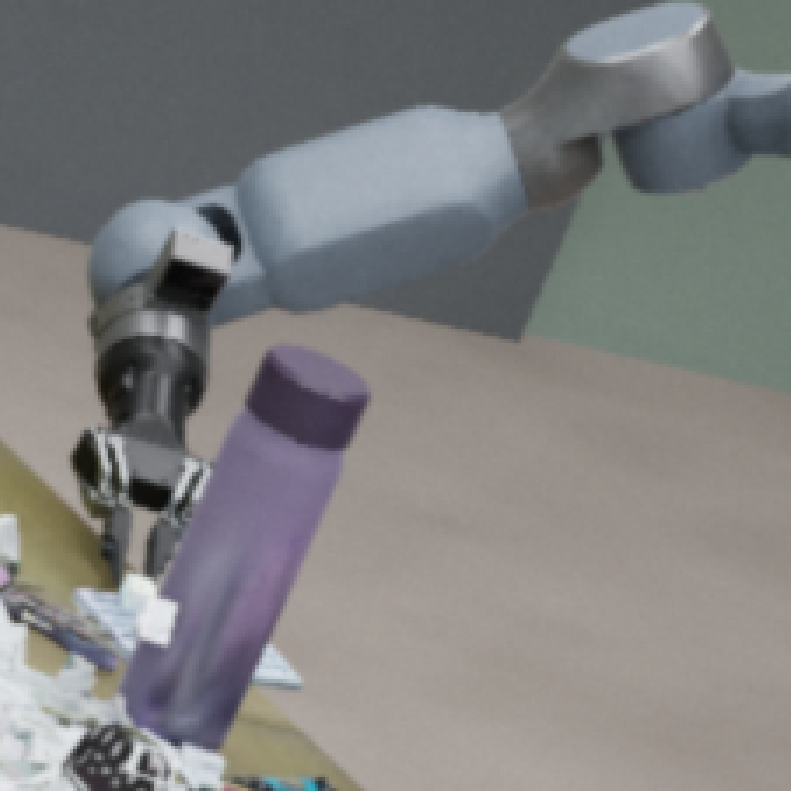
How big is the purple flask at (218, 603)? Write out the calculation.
Physical size: about 20.5 cm
Edges: (160, 738), (291, 438)
Size in the image = sqrt((291 - 160)^2 + (738 - 438)^2) = 327 px
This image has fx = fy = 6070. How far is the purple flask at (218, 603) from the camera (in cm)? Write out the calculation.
Distance from the camera = focal length * physical size / size in the image = 6070 * 20.5 / 327 = 380.5 cm
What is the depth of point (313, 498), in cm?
360.0
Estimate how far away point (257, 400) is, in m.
3.59
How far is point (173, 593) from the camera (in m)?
3.63
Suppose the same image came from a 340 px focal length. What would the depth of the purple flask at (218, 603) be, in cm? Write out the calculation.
Distance from the camera = focal length * physical size / size in the image = 340 * 20.5 / 327 = 21.3 cm
